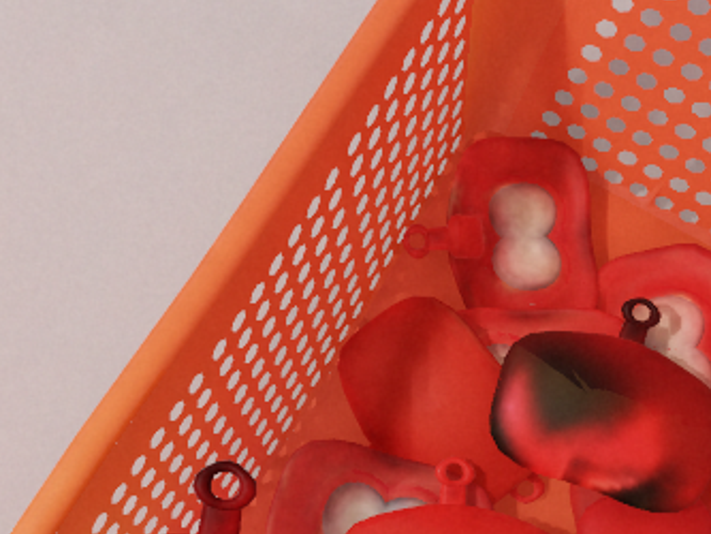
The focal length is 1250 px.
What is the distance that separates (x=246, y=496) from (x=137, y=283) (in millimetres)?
153

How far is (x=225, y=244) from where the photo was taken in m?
0.236

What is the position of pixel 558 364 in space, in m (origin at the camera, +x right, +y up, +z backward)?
(0.047, -0.023, -0.303)

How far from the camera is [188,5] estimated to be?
34.9 centimetres

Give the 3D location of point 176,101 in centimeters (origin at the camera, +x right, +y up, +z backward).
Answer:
(-4.9, 4.5, -34.0)

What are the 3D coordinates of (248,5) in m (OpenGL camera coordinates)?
(-0.030, 0.072, -0.351)

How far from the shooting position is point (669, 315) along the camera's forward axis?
0.323m

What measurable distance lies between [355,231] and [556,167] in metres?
0.070

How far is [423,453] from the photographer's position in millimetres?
307

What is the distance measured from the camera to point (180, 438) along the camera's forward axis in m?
0.251

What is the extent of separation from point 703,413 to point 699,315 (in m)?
0.028

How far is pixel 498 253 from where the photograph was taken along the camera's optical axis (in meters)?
0.324

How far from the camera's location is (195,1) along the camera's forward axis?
0.349 meters

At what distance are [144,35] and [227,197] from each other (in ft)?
0.171

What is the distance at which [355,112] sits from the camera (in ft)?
0.839

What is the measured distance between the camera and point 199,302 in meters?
0.231
